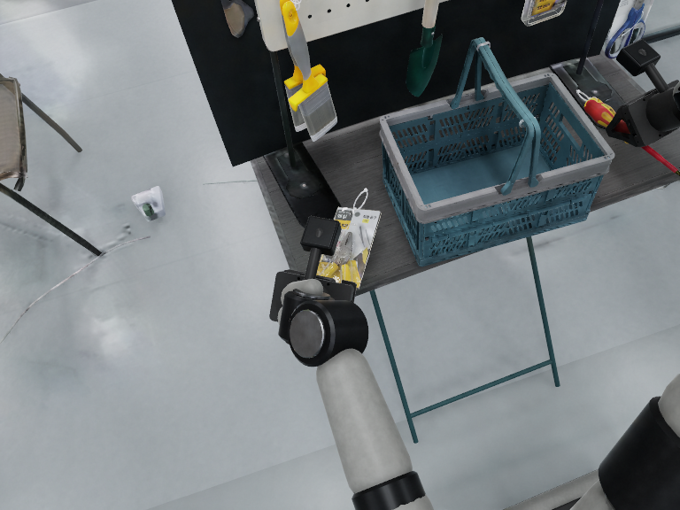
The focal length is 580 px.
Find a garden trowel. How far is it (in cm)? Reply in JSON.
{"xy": [429, 54], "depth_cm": 85.5}
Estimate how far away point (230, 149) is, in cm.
104.0
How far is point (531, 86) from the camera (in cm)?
94.0
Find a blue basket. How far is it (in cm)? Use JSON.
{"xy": [443, 193], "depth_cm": 100.7}
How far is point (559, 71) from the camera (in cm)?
115.0
